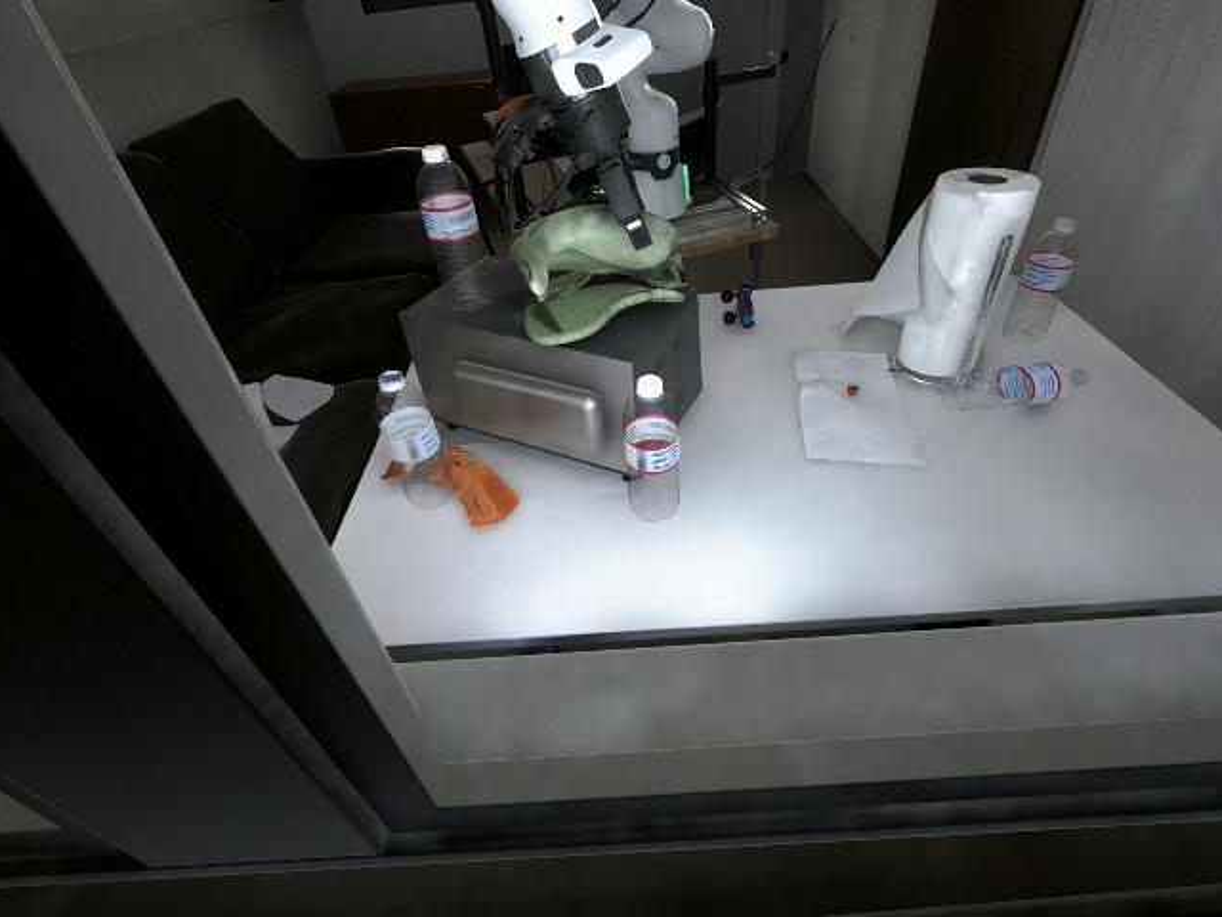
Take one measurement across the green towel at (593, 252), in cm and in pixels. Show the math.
Real span ≈ 13.0 cm
Edge pixels: (582, 206), (610, 318)
Span in the image = √((610 − 582)² + (318 − 206)²) = 115 px
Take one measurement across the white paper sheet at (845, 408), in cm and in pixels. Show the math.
Real span ≈ 15.5 cm
Edge pixels: (800, 408), (905, 408)
Span in the image = 905 − 800 = 105 px
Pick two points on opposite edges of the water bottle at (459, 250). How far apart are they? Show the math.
Real span ≈ 17.7 cm
Edge pixels: (435, 162), (475, 309)
Span in the image = √((475 − 435)² + (309 − 162)²) = 152 px
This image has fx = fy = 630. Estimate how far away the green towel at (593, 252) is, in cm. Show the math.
Depth = focal length × real span / span in the image = 630 × 13.0 / 115 = 71.2 cm
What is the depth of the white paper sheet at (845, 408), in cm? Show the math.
Depth = focal length × real span / span in the image = 630 × 15.5 / 105 = 93.0 cm
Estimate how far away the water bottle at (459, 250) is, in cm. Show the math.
Depth = focal length × real span / span in the image = 630 × 17.7 / 152 = 73.4 cm
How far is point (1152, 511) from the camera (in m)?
0.751
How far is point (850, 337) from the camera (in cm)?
110.1
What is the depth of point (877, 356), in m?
1.036
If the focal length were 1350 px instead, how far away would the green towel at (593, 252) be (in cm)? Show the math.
Depth = focal length × real span / span in the image = 1350 × 13.0 / 115 = 152.6 cm
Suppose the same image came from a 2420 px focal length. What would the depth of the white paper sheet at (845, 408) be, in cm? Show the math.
Depth = focal length × real span / span in the image = 2420 × 15.5 / 105 = 357.2 cm
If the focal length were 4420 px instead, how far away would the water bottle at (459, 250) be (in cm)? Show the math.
Depth = focal length × real span / span in the image = 4420 × 17.7 / 152 = 514.7 cm
